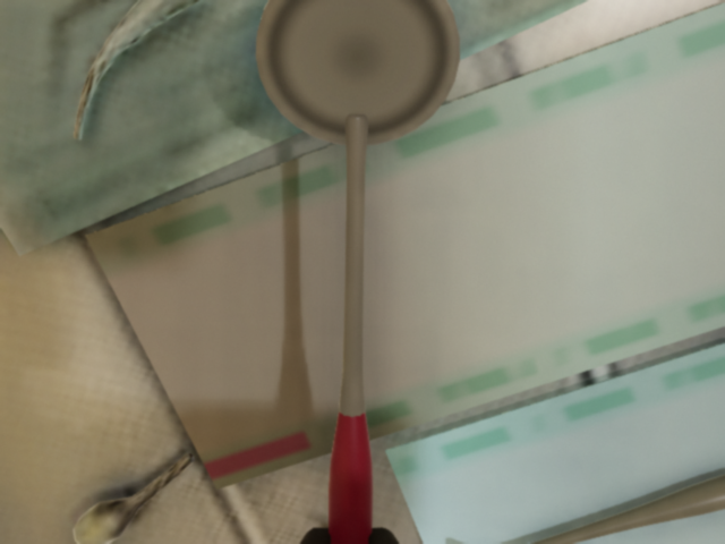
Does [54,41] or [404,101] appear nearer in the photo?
[404,101]

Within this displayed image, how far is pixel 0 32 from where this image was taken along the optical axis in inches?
4.18

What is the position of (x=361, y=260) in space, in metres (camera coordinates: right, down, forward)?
(0.000, -0.001, 0.091)

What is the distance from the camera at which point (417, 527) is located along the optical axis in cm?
13.8

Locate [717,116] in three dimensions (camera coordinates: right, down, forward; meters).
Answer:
(0.052, -0.023, 0.113)

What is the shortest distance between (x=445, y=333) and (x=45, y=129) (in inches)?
2.67

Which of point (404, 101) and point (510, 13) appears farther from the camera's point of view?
point (510, 13)

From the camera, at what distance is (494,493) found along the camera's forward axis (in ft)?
0.447

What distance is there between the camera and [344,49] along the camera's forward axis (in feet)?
0.262

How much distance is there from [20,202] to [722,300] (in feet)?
0.361

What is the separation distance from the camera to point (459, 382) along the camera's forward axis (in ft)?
0.420

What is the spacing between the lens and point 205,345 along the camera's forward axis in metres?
0.124

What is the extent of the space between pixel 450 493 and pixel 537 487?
0.015 metres

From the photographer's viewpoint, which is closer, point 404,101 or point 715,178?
point 404,101

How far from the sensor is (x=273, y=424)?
0.130 m

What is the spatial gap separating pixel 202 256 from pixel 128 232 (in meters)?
0.012

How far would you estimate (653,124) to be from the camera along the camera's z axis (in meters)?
0.113

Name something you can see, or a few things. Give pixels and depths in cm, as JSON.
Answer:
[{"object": "red handled dental mirror", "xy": [312, 64], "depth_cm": 8.1}, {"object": "beige dental probe", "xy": [673, 507], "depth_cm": 13.2}]
